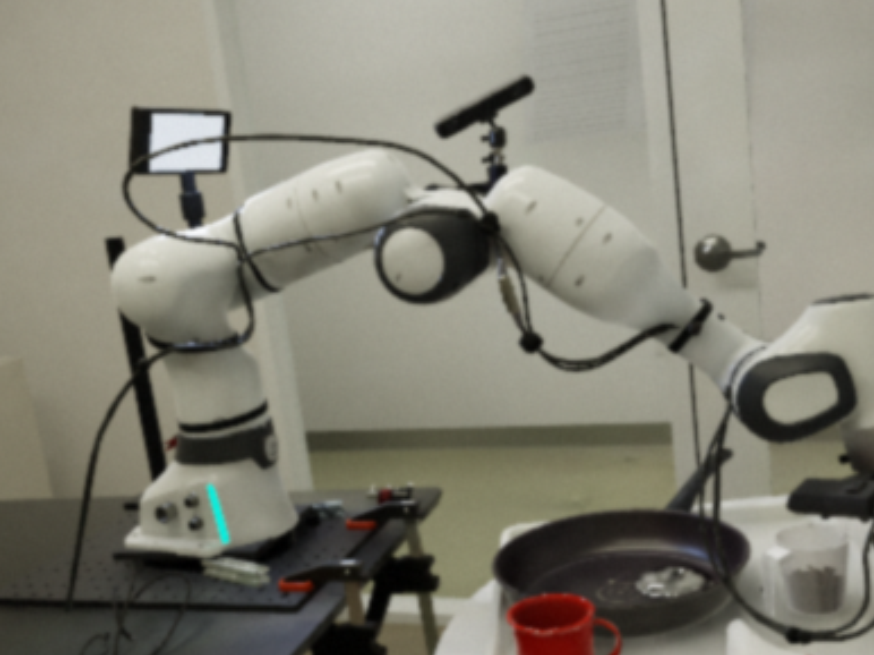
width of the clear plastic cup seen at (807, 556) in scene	9.3 centimetres.
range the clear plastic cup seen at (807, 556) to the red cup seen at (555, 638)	31.2 centimetres.
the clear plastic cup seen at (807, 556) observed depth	113.4 centimetres.
